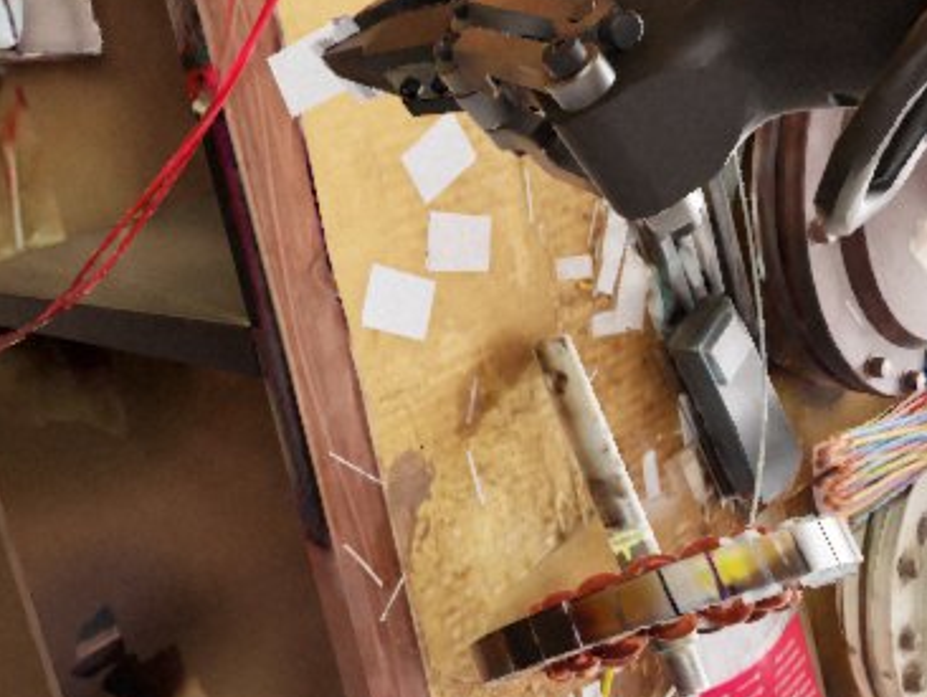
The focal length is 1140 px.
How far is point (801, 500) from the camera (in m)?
0.54
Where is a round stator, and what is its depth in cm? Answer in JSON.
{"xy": [614, 619], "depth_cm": 33.5}
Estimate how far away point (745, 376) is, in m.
0.47
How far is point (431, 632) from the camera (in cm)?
41.7
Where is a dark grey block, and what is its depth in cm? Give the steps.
Location: (697, 333)
Endpoints: (663, 366), (749, 336)
Span in the image = √((749 − 663)² + (366 − 336)²) = 91 px
Real span ≈ 3.6 cm
Distance = focal length × real span / span in the image = 1140 × 3.6 / 91 = 45.1 cm
